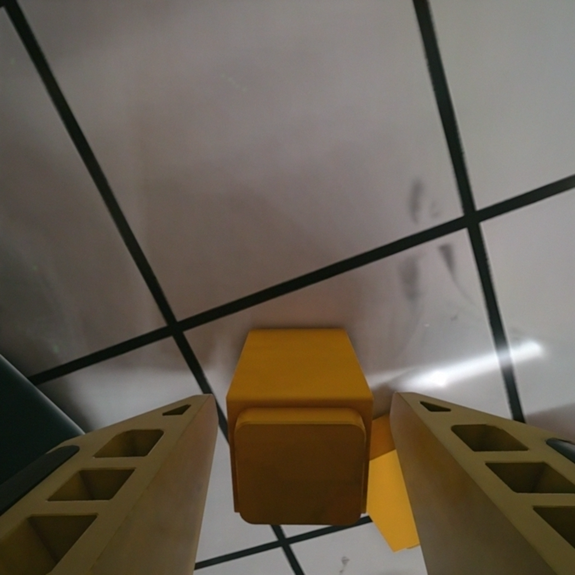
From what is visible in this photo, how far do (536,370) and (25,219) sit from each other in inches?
6.80

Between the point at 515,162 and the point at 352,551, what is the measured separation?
0.154m

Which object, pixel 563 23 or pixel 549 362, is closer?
pixel 563 23

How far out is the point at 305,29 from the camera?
3.20 inches

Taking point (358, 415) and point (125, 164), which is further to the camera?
point (125, 164)

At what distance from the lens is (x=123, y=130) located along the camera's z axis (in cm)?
8.8

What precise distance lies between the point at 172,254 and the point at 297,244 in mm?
39

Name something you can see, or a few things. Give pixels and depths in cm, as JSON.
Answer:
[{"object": "orange toy brick", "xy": [307, 454], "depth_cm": 6.3}]

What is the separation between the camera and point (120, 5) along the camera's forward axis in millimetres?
81

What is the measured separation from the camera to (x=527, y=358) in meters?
0.103

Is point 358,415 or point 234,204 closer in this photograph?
point 358,415

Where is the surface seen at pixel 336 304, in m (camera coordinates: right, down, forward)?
(0.016, 0.005, 0.100)

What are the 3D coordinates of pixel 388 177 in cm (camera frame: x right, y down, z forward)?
(3.0, -3.2, 9.0)

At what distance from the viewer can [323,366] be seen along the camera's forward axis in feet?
0.254

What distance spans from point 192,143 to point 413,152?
64 millimetres

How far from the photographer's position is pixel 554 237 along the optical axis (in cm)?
9.3

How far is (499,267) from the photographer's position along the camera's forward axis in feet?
0.315

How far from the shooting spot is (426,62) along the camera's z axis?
0.271 ft
